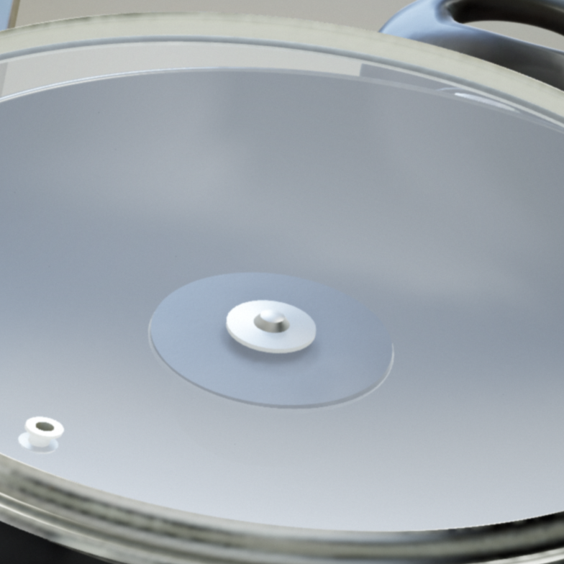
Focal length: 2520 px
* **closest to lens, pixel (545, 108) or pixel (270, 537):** Pixel (270, 537)
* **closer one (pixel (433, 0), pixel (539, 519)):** Pixel (539, 519)
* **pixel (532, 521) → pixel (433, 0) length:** 27.4 centimetres
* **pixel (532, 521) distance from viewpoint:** 51.3 centimetres
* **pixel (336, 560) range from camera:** 50.4 centimetres
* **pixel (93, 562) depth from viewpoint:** 50.6 centimetres
